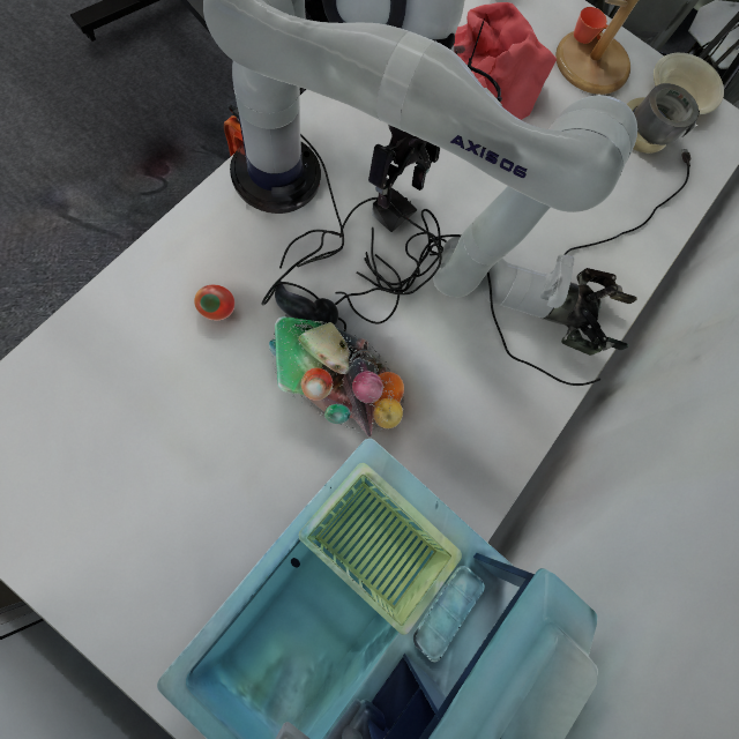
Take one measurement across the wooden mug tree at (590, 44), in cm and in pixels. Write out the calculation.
True size ≈ 14.2 cm
Edges: (560, 41), (623, 48)
Size in pixels = √((623 − 560)² + (48 − 41)²) = 63 px
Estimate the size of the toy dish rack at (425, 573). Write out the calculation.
True size ≈ 18.5 cm
Edges: (329, 497), (434, 595)
Size in pixels = √((434 − 329)² + (595 − 497)²) = 144 px
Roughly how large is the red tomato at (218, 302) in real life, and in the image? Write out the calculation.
True size ≈ 6.1 cm
Edges: (193, 302), (234, 302)
Size in pixels = 234 − 193 = 41 px
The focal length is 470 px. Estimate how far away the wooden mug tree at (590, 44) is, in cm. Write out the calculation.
Depth = focal length × true size ÷ size in pixels = 470 × 14.2 ÷ 63 = 105.9 cm
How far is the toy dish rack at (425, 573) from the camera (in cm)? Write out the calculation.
Depth = focal length × true size ÷ size in pixels = 470 × 18.5 ÷ 144 = 60.4 cm
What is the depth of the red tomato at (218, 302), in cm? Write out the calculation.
Depth = focal length × true size ÷ size in pixels = 470 × 6.1 ÷ 41 = 69.9 cm
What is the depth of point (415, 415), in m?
0.774
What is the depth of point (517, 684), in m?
0.393
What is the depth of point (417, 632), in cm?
58.8
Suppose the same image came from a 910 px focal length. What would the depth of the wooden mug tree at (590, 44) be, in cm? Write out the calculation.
Depth = focal length × true size ÷ size in pixels = 910 × 14.2 ÷ 63 = 205.1 cm
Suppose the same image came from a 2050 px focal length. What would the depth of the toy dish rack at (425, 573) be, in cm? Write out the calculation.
Depth = focal length × true size ÷ size in pixels = 2050 × 18.5 ÷ 144 = 263.4 cm
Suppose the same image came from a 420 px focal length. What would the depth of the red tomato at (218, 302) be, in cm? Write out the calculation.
Depth = focal length × true size ÷ size in pixels = 420 × 6.1 ÷ 41 = 62.5 cm
